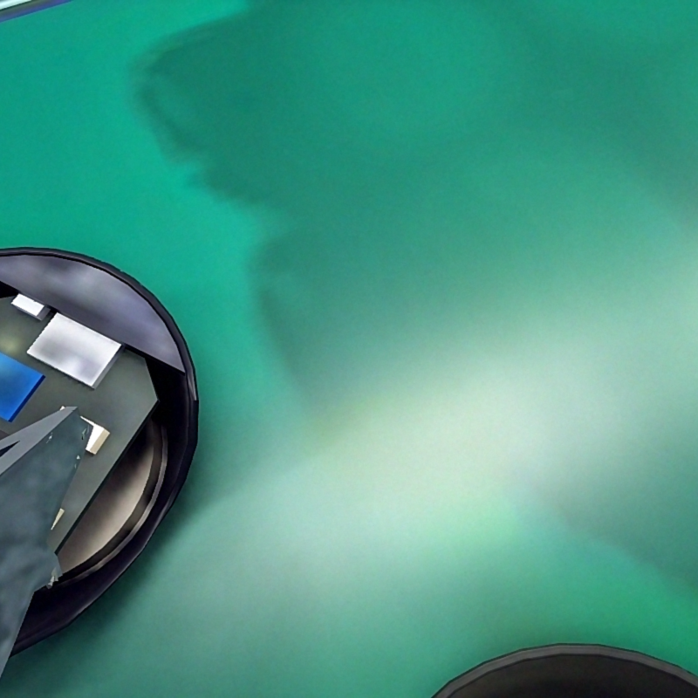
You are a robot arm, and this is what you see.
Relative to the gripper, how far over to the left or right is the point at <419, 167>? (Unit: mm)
8 mm right
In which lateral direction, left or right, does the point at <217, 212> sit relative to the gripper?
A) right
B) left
B
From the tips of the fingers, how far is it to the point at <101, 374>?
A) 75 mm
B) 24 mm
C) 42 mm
A
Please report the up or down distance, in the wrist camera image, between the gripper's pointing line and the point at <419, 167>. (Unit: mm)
6 mm up
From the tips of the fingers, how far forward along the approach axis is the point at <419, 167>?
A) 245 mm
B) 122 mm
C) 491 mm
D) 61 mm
B
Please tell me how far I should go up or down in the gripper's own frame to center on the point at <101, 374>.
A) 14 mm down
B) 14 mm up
A
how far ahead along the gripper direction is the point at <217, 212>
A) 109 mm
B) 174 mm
A
